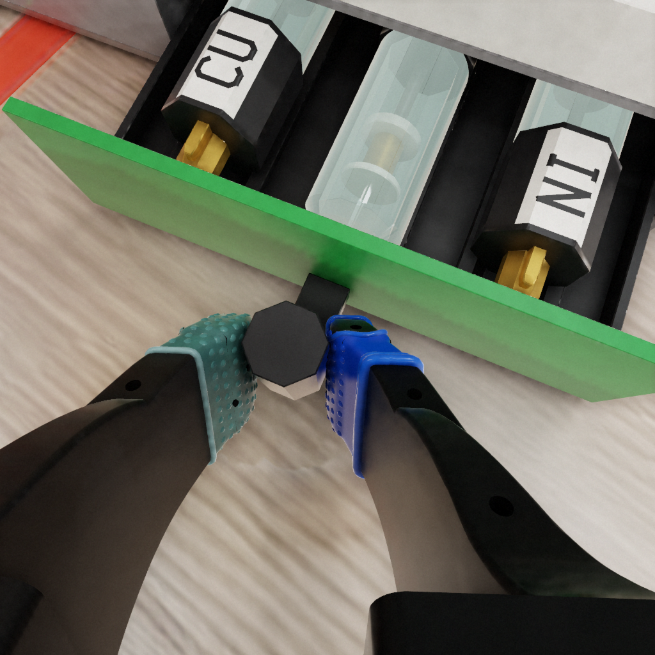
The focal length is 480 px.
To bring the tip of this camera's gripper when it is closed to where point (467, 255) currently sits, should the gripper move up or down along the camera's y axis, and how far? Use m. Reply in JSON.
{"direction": "up", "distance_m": 0.022}

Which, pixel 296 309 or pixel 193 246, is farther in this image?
pixel 193 246

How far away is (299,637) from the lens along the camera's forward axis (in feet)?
0.42

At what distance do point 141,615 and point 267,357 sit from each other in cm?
8.7

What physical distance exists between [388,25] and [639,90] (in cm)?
5.8

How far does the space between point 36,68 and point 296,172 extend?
0.10m

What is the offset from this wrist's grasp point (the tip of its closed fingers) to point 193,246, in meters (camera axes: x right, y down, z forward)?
(-0.034, -0.028, 0.031)

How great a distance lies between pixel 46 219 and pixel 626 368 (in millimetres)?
170

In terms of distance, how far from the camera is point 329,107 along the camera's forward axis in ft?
0.51

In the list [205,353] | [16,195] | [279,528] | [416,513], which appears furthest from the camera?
[16,195]

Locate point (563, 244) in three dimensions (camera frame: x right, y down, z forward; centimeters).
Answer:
(5.5, -2.0, 11.3)

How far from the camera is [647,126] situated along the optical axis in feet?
0.50

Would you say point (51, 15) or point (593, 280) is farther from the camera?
point (51, 15)

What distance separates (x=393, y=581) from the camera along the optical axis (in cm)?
13.2

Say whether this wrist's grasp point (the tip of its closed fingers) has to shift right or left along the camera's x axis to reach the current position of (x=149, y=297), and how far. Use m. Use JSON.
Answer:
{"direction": "left", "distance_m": 0.047}

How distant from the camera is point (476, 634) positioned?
3.5 cm

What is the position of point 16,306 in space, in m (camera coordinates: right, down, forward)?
(-0.097, -0.006, 0.150)

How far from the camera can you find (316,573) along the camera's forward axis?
13.2cm

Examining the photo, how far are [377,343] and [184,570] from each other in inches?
3.50

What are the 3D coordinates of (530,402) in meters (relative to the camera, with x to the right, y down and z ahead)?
(0.060, 0.022, 0.143)

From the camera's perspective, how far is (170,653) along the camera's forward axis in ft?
0.42

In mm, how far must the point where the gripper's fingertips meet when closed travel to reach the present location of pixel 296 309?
23

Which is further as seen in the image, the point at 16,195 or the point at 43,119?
the point at 16,195

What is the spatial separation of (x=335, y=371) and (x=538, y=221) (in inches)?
2.37

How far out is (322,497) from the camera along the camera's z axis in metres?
0.14

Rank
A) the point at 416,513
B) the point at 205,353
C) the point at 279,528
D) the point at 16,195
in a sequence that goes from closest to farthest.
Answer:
the point at 416,513
the point at 205,353
the point at 279,528
the point at 16,195

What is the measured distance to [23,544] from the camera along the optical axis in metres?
0.05
